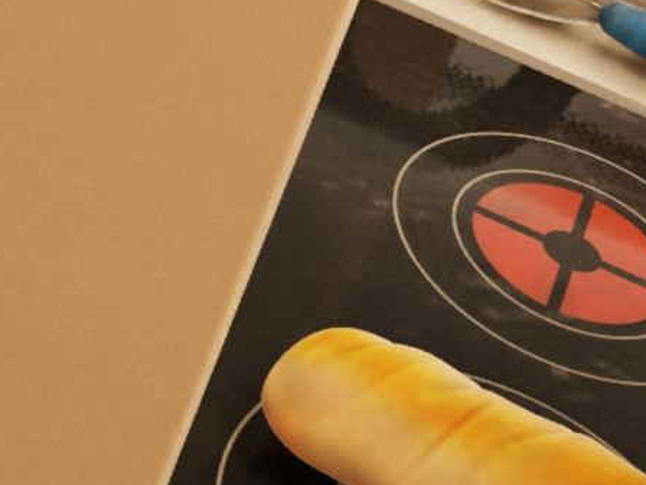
Which one's nearer, the spot at pixel (261,324) or the spot at pixel (120,326)? -> the spot at pixel (120,326)
Pick the nearer of the spot at pixel (449,18) and the breadstick at (323,403). -> the breadstick at (323,403)
I'd like the distance from the camera to the spot at pixel (456,82). -> 22.7 inches
does the spot at pixel (478,48) sit further than 50 inches away from the lens -> no
